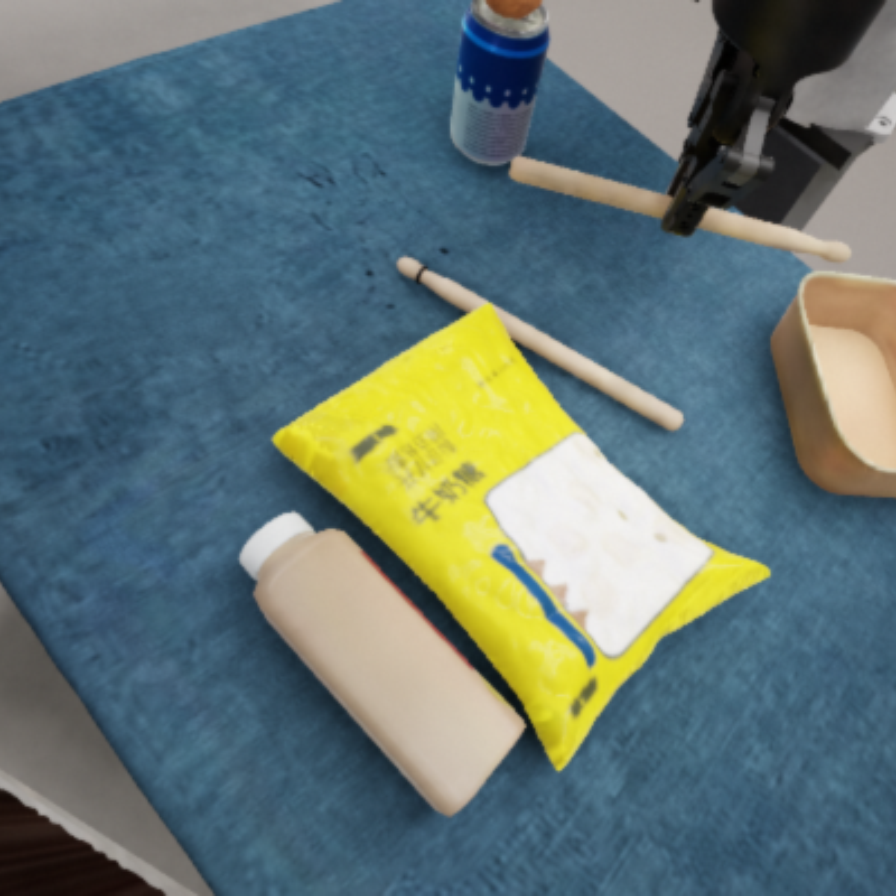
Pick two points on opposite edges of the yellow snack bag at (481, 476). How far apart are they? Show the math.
Real size: about 22.3 cm
Edge pixels: (379, 367), (649, 656)
Size in the image = sqrt((649 - 379)^2 + (656 - 367)^2) = 396 px
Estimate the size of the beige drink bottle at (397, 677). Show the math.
Real size: about 14.7 cm
Edge pixels: (276, 549), (488, 774)
Size in the image = sqrt((488 - 276)^2 + (774 - 549)^2) = 309 px
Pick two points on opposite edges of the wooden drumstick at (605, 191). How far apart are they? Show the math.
Real size: about 10.5 cm
Edge pixels: (510, 166), (667, 208)
Size in the image = sqrt((667 - 510)^2 + (208 - 166)^2) = 163 px
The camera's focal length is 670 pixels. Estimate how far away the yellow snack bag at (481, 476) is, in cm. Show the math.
Distance from the camera = focal length * real size / size in the image = 670 * 22.3 / 396 = 37.7 cm
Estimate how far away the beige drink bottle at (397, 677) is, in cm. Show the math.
Distance from the camera = focal length * real size / size in the image = 670 * 14.7 / 309 = 31.9 cm
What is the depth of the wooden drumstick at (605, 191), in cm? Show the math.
Distance from the camera = focal length * real size / size in the image = 670 * 10.5 / 163 = 43.2 cm
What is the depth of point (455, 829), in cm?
33.4
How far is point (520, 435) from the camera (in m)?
0.40
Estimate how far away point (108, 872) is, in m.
0.73
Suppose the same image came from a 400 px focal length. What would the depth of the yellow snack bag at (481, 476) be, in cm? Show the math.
Distance from the camera = focal length * real size / size in the image = 400 * 22.3 / 396 = 22.5 cm
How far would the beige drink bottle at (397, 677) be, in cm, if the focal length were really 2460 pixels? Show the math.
Distance from the camera = focal length * real size / size in the image = 2460 * 14.7 / 309 = 117.0 cm
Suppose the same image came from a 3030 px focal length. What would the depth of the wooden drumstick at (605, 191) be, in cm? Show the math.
Distance from the camera = focal length * real size / size in the image = 3030 * 10.5 / 163 = 195.2 cm
